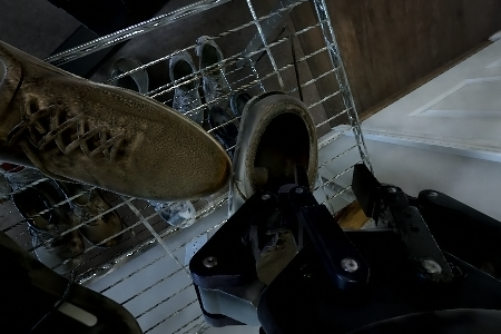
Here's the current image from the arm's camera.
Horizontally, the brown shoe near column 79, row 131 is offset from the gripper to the left.
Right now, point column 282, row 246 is 12.3 centimeters from the gripper tips.
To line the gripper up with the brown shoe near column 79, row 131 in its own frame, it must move 3.3 centimeters up.
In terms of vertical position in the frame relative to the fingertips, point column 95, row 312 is further down.
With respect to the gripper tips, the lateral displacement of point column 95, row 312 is 25.5 centimeters to the left.
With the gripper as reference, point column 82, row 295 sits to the left.
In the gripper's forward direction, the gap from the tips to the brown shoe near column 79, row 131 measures 0.8 centimeters.
